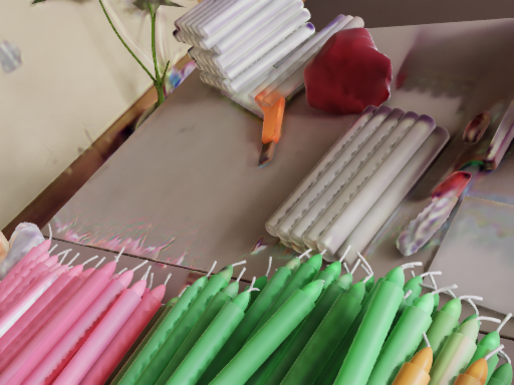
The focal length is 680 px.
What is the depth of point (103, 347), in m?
0.772
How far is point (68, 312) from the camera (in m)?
0.794
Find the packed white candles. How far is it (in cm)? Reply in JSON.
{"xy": [355, 175], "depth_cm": 80.5}
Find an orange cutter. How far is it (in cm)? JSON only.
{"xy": [267, 135], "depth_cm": 102.5}
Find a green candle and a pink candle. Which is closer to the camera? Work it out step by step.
Green candle: at (276, 334), depth: about 61.9 cm
Pink candle: at (106, 369), depth: about 76.2 cm
Comparison: 61.9 < 76.2
Closer to the camera: green candle
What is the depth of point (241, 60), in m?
1.208
